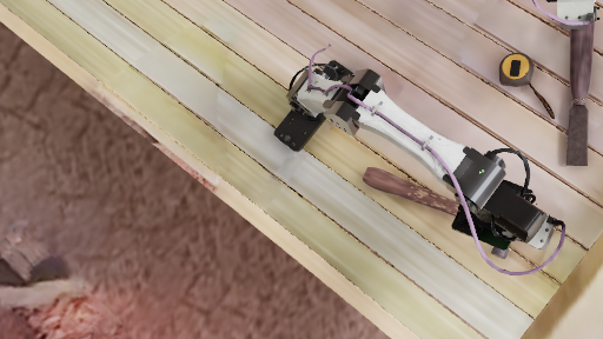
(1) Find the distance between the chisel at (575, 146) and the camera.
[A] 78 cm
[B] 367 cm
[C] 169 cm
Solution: C
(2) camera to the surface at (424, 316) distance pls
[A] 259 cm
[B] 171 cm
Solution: B
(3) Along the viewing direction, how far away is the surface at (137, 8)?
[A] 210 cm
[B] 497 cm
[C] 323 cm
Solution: A
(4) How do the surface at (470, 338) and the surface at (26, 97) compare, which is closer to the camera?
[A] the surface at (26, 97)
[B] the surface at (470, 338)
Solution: B
